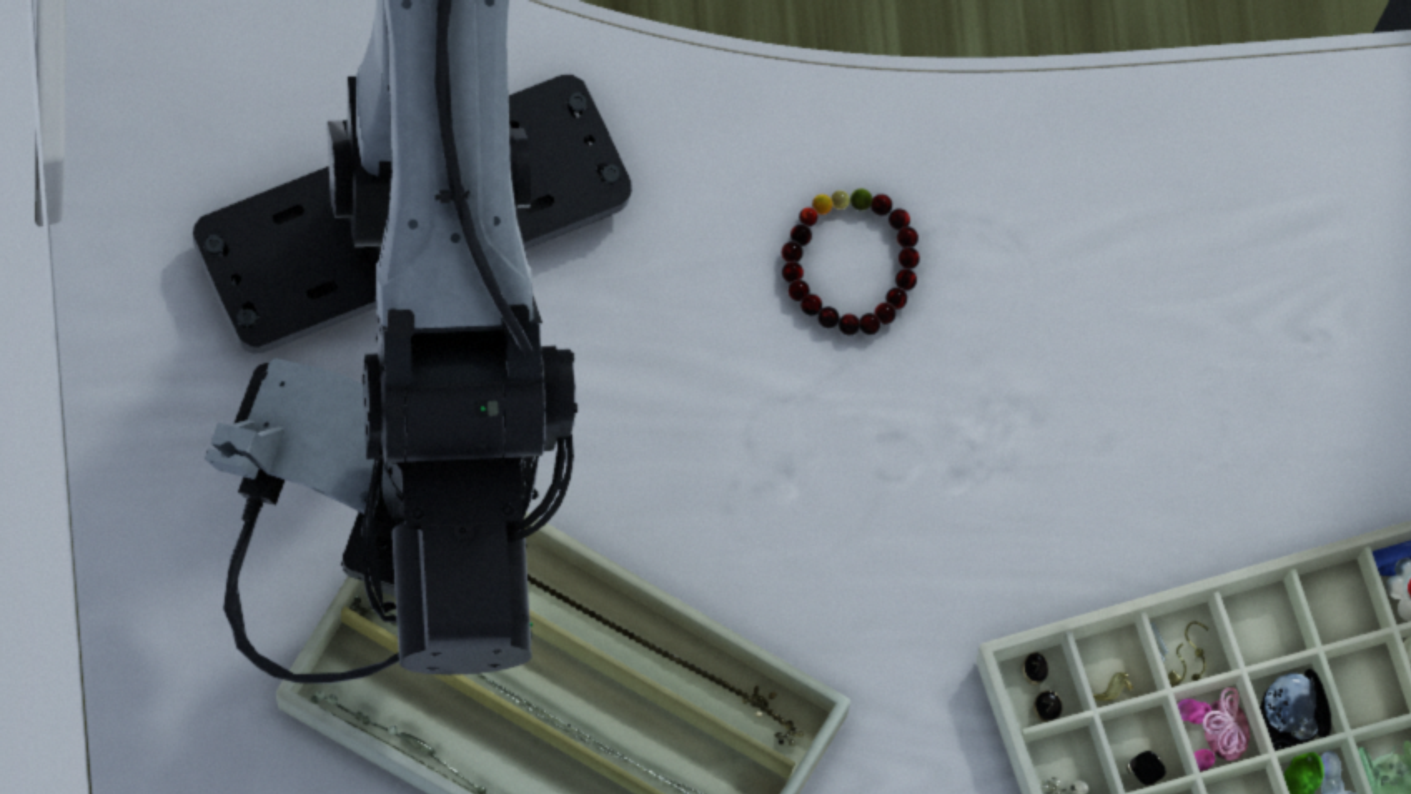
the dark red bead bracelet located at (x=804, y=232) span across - 0.2 ft.
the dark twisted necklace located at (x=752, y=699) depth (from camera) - 9.3 ft.
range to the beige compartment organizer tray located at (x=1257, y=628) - 9.4 ft.
